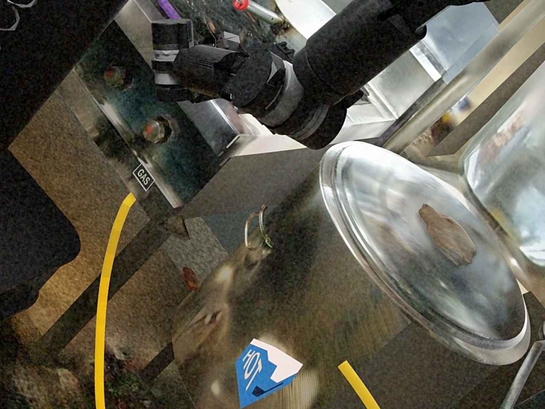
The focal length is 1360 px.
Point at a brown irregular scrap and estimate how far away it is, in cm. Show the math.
Position in the image: (448, 229)
Endpoints: (420, 208), (472, 259)
Apparent size = sqrt((472 - 420)**2 + (259 - 208)**2) = 73 px
Real size ~ 14.5 cm
Distance from the camera = focal length * real size / apparent size = 1360 * 14.5 / 73 = 270.1 cm
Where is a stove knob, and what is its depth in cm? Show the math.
Position in the image: (162, 128)
Endpoints: (156, 115), (165, 144)
Apparent size = sqrt((165 - 156)**2 + (144 - 115)**2) = 30 px
Real size ~ 5.8 cm
Distance from the camera = focal length * real size / apparent size = 1360 * 5.8 / 30 = 262.9 cm
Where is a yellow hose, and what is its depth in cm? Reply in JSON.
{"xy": [99, 379], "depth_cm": 278.4}
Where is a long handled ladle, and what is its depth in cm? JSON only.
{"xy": [512, 396], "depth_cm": 248.4}
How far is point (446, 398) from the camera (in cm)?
269.2
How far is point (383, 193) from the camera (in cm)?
270.7
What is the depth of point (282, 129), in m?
2.056
